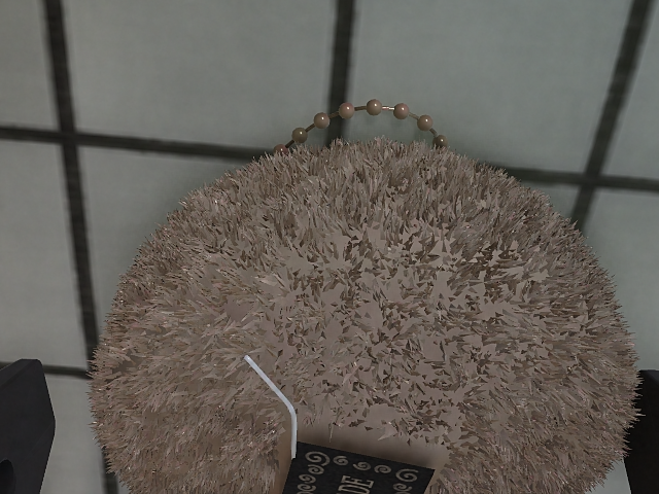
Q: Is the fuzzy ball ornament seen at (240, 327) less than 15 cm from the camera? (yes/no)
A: Yes.
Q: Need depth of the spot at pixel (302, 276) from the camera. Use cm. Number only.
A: 8.5
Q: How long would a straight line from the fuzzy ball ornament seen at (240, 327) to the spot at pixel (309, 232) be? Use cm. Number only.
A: 1.3
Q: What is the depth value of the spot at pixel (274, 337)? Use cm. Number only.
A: 8.4
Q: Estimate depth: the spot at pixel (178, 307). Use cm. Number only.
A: 9.1
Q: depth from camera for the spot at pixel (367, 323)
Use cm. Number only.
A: 8.3
